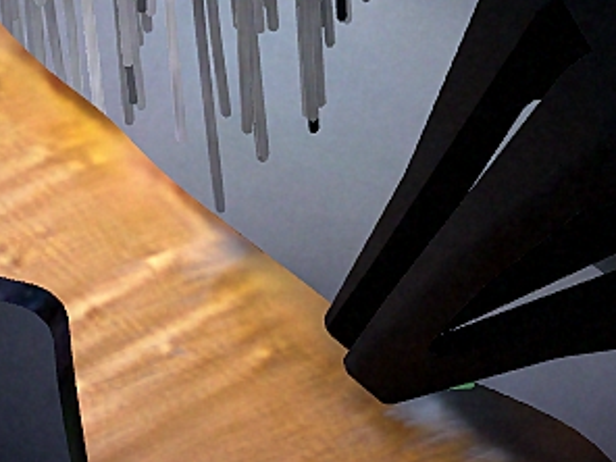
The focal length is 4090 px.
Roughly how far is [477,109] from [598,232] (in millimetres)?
44

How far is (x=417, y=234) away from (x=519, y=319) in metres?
0.024

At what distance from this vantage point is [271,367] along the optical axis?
767 millimetres

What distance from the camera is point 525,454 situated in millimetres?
747

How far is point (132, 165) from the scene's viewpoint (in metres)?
0.813

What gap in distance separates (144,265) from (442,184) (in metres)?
0.076

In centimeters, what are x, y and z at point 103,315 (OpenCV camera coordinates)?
(-3.9, 1.6, 78.0)

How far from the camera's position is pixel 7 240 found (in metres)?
0.797

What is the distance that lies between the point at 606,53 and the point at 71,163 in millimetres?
144

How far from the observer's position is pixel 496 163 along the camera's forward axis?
2.373 ft

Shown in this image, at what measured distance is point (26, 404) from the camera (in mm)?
601

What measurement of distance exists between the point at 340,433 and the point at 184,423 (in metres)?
0.029

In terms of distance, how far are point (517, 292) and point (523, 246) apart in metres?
0.041

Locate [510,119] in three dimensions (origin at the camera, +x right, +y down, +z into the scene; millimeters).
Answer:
(37, -20, 738)

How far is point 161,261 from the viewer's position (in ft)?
2.595

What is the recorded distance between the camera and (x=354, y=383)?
0.763m

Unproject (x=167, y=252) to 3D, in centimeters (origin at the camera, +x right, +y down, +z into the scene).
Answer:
(-2.7, 0.4, 79.3)

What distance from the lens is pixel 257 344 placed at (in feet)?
2.534
